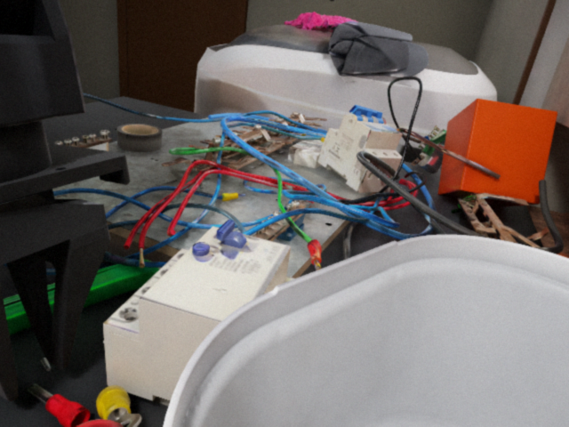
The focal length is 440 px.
Of the dark grey wire @ column 406, row 195 and the dark grey tape roll @ column 149, row 136, the more distant from the viewpoint is the dark grey tape roll.
From the lens, the spot at pixel column 477, row 366 is about 209 mm away.
The scene depth at the blue wire @ column 356, row 209 is 270 mm.
